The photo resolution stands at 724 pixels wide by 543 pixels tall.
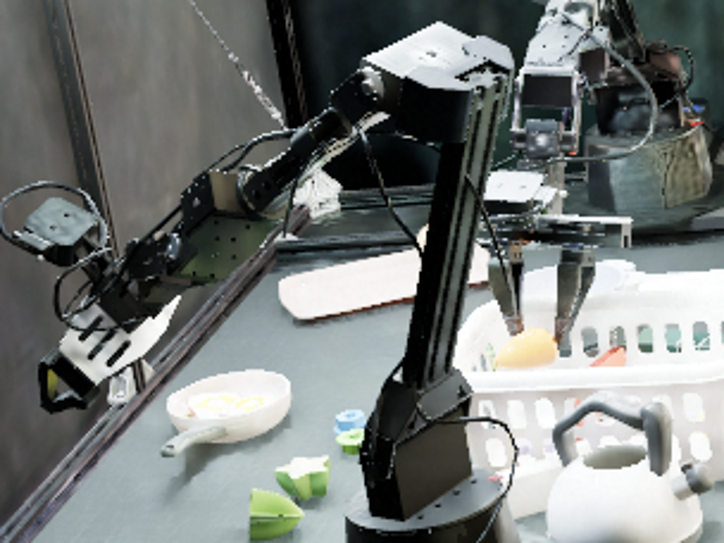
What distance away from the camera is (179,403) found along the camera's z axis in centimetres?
264.7

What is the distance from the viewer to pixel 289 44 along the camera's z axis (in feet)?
10.459

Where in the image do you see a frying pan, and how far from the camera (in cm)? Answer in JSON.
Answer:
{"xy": [244, 382], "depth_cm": 267.1}

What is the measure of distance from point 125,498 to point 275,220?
1.567 feet

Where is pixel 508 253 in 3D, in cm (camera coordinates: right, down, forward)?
(12.6, -1.5, 241.0)

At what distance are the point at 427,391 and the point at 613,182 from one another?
0.919 m

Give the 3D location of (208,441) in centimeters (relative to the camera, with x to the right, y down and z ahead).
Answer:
(-14.0, 15.6, 254.8)

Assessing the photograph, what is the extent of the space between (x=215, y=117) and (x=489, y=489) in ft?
3.228

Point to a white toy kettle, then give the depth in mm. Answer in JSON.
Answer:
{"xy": [594, 501], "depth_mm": 2178}

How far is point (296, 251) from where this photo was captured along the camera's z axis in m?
3.097

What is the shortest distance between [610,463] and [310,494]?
0.946 ft

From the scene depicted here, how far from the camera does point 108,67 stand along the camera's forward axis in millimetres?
2740

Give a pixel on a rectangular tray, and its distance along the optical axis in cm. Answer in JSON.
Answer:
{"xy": [351, 282], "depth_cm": 297.6}

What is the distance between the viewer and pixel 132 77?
279.7 cm

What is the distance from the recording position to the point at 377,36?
317.9cm

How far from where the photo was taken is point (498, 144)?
10.578 feet

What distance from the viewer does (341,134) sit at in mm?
2024
